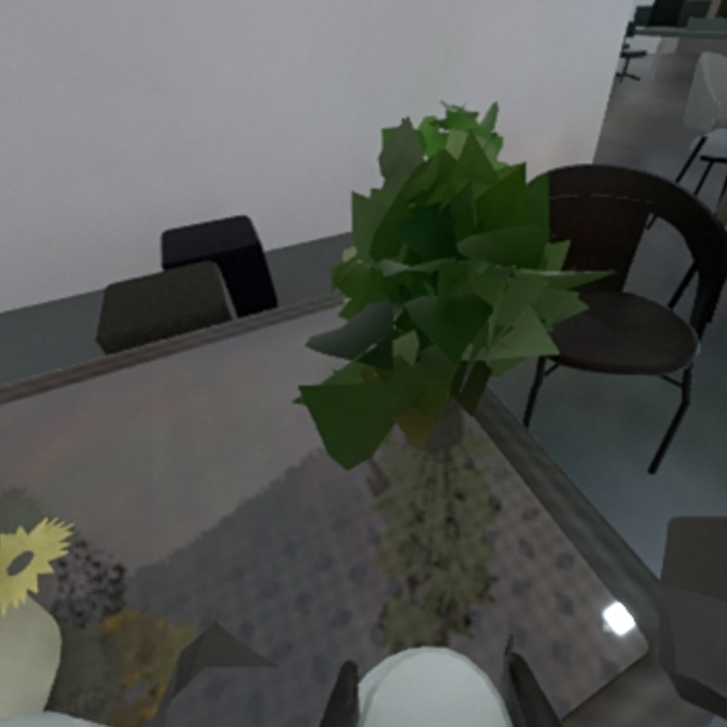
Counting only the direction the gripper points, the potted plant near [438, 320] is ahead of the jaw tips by 4 inches.
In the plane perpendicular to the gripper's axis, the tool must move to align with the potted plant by 0 inches right and 2 inches up.
